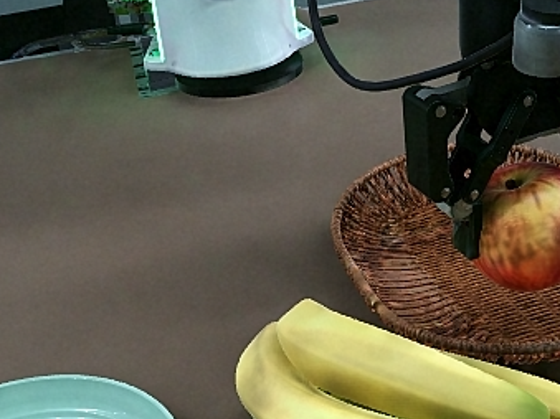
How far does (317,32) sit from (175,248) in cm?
27.3

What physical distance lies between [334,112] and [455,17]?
28.3cm

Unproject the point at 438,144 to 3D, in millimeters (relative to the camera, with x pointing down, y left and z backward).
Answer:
(-34, -82, -527)

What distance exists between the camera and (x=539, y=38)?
1.419 feet

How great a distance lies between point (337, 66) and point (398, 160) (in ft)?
0.81

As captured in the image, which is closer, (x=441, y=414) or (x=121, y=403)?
(x=441, y=414)

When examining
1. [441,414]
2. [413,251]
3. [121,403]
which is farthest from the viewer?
[413,251]

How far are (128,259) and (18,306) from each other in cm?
9.3

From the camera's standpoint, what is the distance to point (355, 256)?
0.74 meters

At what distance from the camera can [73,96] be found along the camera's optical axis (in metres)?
1.15

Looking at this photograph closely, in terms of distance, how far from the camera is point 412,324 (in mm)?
659

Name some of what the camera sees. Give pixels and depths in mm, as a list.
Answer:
- red apple [527, 248]: 557 mm

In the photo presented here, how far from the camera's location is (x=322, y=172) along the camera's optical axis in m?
0.91

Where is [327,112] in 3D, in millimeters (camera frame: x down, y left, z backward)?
(-96, -48, -1018)

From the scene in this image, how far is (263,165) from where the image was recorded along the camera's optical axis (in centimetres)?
93.3

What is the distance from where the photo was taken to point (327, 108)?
40.49 inches

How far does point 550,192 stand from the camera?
559mm

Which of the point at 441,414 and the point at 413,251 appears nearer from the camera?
the point at 441,414
